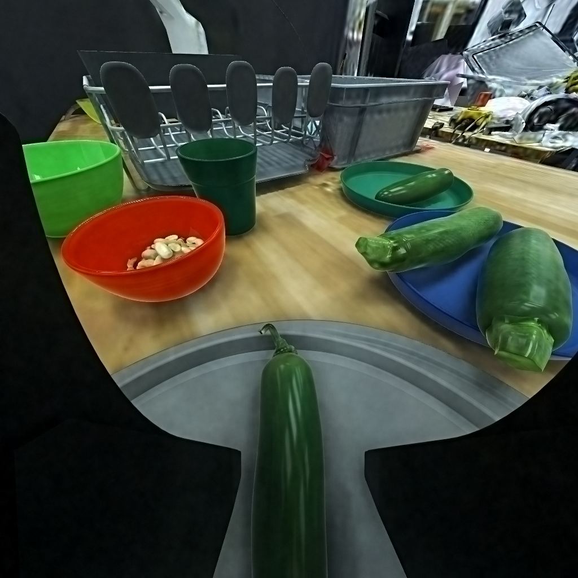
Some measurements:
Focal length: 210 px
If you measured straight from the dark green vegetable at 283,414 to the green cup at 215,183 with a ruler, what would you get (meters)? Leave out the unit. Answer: 0.193
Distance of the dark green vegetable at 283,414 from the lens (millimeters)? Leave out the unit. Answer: 91
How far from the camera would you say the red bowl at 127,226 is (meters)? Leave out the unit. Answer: 0.189
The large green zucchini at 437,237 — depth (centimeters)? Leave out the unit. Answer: 15.8
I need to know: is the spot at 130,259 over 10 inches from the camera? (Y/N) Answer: N
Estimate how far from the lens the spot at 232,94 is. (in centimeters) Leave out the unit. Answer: 24.5
